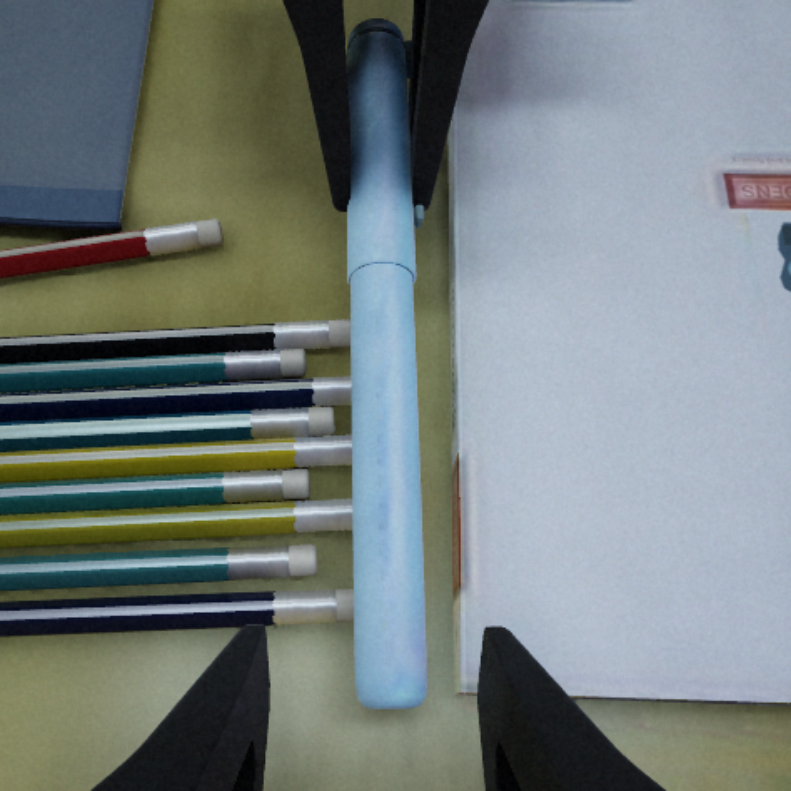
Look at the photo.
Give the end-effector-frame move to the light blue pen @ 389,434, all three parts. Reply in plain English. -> I can touch the light blue pen @ 389,434 with my fingertips by moving 0.3 cm to the right, 1.5 cm up and 3.8 cm forward.
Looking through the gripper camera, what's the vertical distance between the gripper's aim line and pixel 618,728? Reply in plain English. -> In the tool frame, the up-or-down offset from the tool line to pixel 618,728 is 5.0 cm down.
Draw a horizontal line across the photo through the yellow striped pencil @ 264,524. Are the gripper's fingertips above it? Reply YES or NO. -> NO.
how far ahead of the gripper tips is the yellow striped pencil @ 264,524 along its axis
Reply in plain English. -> Moving straight along its axis, the tool tip reaches the level of the yellow striped pencil @ 264,524 after 5.8 cm.
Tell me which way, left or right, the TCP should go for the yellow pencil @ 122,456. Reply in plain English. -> The yellow pencil @ 122,456 is positioned to the gripper's left.
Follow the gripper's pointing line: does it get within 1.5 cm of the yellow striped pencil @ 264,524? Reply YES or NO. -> NO
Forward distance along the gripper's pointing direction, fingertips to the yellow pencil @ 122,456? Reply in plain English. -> The gripper's remaining advance to be level with the yellow pencil @ 122,456 is 6.9 cm.
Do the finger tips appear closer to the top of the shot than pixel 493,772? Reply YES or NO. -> YES.
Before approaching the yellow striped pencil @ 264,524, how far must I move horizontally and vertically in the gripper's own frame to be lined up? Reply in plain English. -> The in-plane displacement from the gripper axis to the yellow striped pencil @ 264,524 amounts to 2.3 cm to the left and 1.9 cm down.
